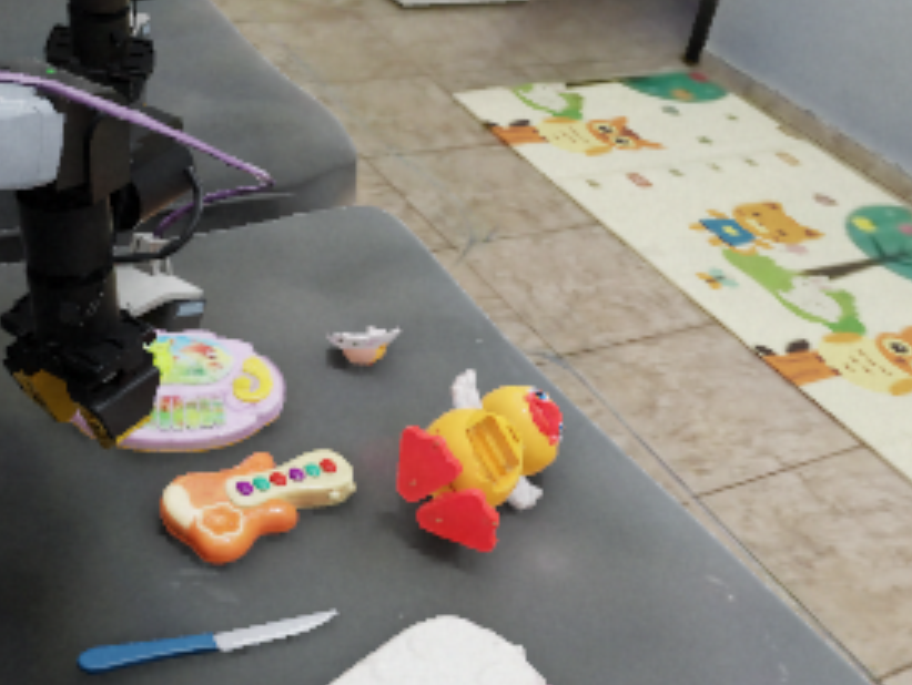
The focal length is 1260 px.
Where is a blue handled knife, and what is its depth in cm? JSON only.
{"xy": [221, 643], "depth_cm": 94.1}
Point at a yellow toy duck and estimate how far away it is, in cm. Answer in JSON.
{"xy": [507, 427], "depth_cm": 110.8}
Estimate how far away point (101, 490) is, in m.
1.062
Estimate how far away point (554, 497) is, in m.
1.142
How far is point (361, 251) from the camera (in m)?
1.446
